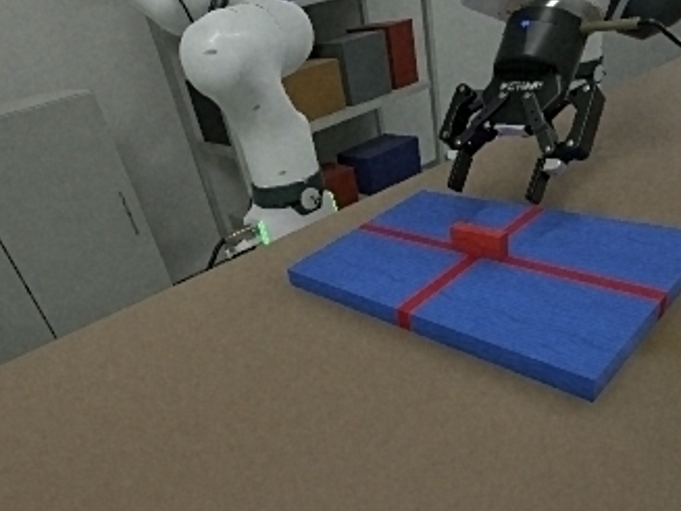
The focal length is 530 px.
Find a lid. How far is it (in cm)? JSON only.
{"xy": [530, 311], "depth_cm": 42.1}
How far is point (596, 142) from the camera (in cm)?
77.1
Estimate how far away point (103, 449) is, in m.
0.41
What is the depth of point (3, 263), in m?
1.49
